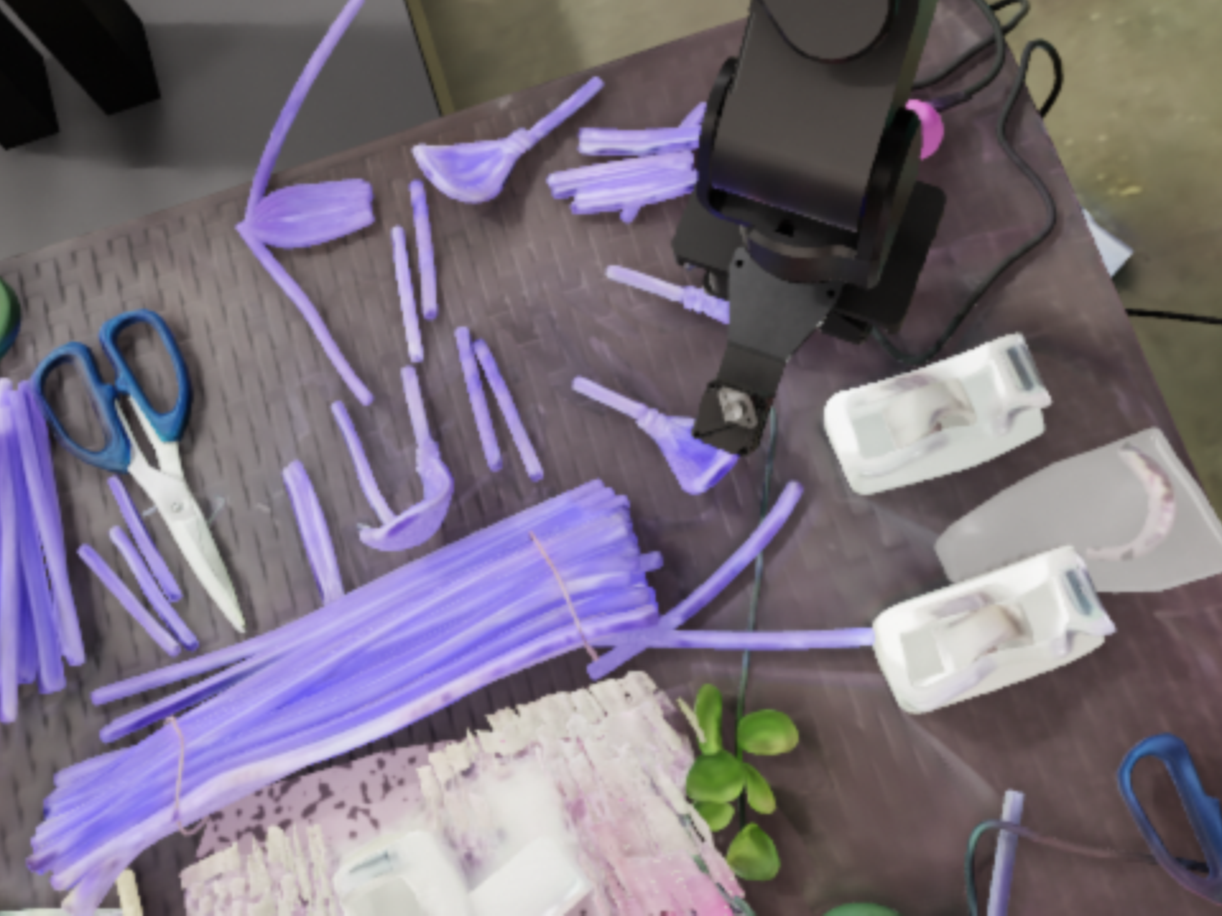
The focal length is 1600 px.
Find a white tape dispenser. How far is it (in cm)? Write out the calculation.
Pixel: (1008, 409)
Endpoints: (837, 452), (1043, 382)
Size in the image = √((1043 - 837)² + (452 - 382)²) = 218 px
Physical size ≈ 9.9 cm
Depth = focal length × physical size / size in the image = 1600 × 9.9 / 218 = 72.7 cm
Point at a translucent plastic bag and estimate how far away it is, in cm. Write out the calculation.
Pixel: (1123, 511)
Endpoints: (956, 584), (1203, 494)
Size in the image = √((1203 - 956)² + (584 - 494)²) = 263 px
Physical size ≈ 12.1 cm
Depth = focal length × physical size / size in the image = 1600 × 12.1 / 263 = 73.6 cm
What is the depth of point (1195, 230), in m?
1.535
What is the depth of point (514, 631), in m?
0.729
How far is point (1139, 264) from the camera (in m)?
1.531
